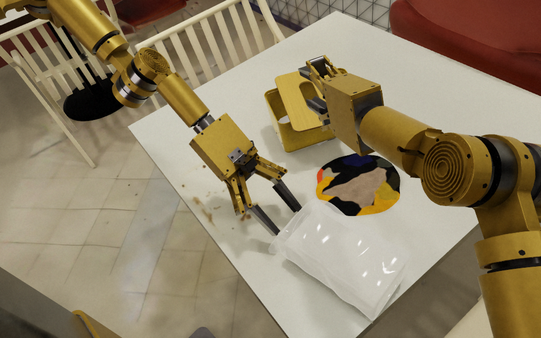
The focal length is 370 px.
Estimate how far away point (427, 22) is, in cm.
109.1
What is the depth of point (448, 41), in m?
1.055
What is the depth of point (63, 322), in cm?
57.8
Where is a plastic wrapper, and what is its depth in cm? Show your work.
Position in the image: (353, 261)
Endpoints: (291, 219), (395, 290)
Size in the image = √((395 - 291)² + (290 - 219)²) = 126 px
Physical size ≈ 20.3 cm
Depth = focal length · physical size / size in the image = 370 · 20.3 / 126 = 59.6 cm
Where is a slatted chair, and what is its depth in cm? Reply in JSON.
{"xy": [83, 57], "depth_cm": 202.5}
